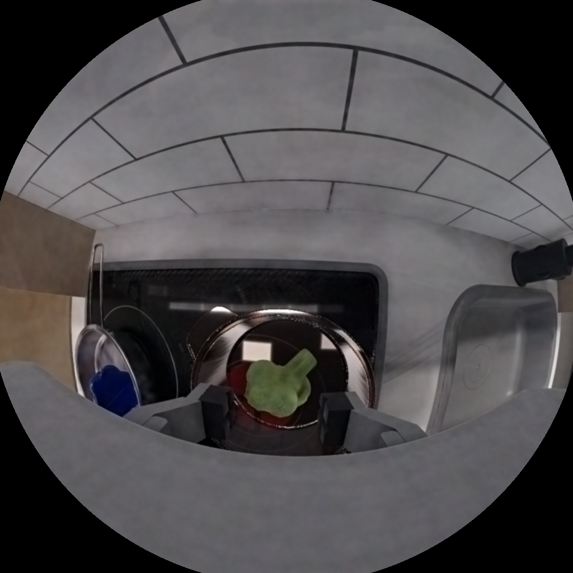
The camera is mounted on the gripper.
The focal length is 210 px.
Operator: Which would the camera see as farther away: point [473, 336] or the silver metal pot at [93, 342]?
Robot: point [473, 336]
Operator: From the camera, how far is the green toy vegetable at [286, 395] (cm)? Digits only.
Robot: 8.7
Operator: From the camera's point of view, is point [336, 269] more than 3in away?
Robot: Yes.
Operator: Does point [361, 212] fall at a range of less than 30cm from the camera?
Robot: Yes.
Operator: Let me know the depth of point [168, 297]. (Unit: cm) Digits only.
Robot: 13.2
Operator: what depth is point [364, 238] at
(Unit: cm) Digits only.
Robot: 12.9
